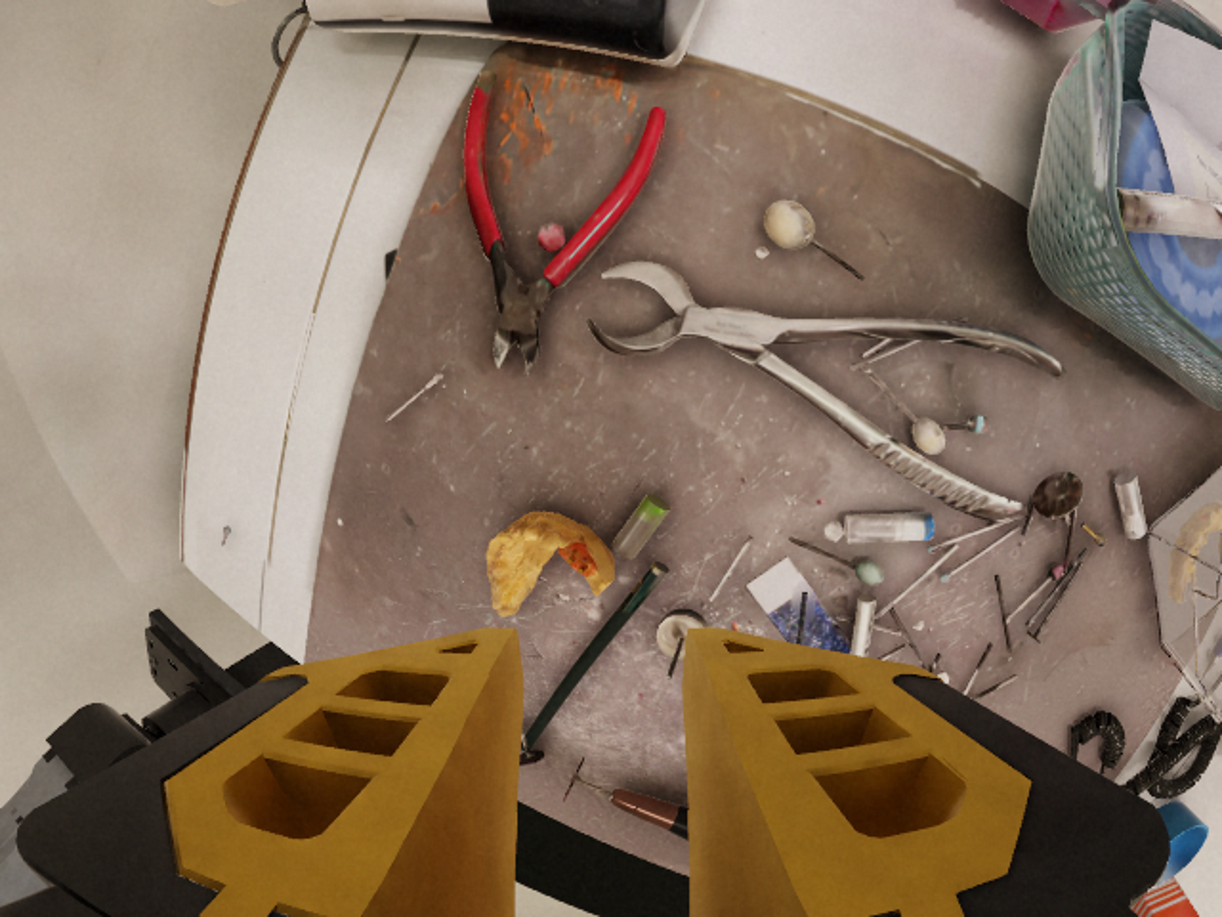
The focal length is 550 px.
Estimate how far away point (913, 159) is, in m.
0.18
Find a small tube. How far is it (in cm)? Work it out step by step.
Position in the image: (631, 539)
Edges: (619, 553), (661, 498)
Apparent span = √((661 − 619)² + (553 − 498)²) = 69 px
Actual span ≈ 2.8 cm
Distance from the camera = focal length × actual span ÷ apparent span = 550 × 2.8 ÷ 69 = 22.3 cm
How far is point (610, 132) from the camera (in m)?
0.21
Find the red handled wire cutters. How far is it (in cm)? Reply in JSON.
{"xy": [518, 295], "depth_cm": 22.1}
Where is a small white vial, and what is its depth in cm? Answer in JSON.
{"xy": [1131, 530], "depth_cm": 16.8}
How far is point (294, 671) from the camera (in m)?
0.05
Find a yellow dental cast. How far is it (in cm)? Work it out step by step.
Position in the image: (516, 575)
Edges: (487, 571), (604, 544)
Apparent span = √((604 − 487)² + (571 − 544)²) = 120 px
Actual span ≈ 5.1 cm
Distance from the camera = focal length × actual span ÷ apparent span = 550 × 5.1 ÷ 120 = 23.4 cm
